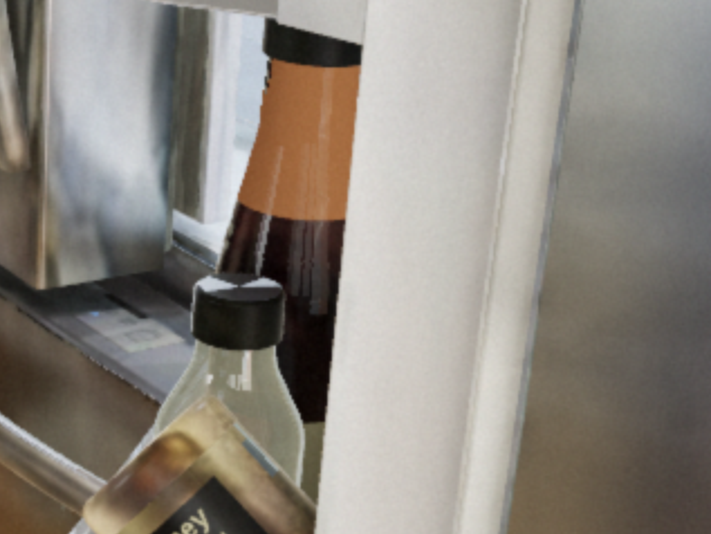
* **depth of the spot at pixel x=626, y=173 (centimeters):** 39.0
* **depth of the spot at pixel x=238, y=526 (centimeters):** 51.4
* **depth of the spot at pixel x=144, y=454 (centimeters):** 51.4
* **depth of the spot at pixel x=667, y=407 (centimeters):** 40.5
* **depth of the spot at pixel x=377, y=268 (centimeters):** 45.4
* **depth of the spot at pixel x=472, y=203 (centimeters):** 44.1
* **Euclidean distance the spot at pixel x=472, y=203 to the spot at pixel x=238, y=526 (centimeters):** 13.5
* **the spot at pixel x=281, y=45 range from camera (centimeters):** 59.4
